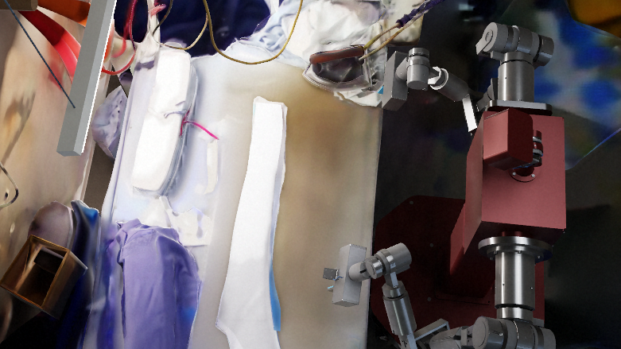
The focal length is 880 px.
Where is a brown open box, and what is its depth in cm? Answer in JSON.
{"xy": [30, 276], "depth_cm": 243.9}
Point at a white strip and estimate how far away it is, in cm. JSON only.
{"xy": [254, 227], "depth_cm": 251.0}
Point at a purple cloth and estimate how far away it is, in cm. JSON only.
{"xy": [165, 264], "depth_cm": 241.0}
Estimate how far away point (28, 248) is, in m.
2.352
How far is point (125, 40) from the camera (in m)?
2.847
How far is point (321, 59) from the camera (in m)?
2.618
